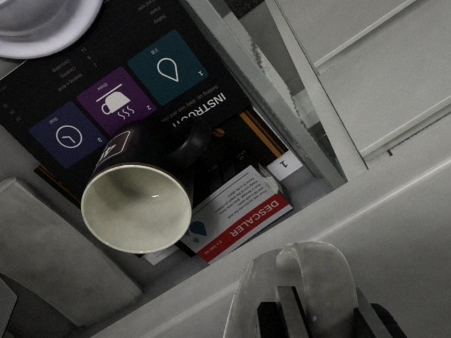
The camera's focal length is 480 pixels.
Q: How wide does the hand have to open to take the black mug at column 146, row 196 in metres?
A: The estimated width of the black mug at column 146, row 196 is 0.082 m.
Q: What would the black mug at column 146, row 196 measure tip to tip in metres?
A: At full length, the black mug at column 146, row 196 measures close to 0.122 m.
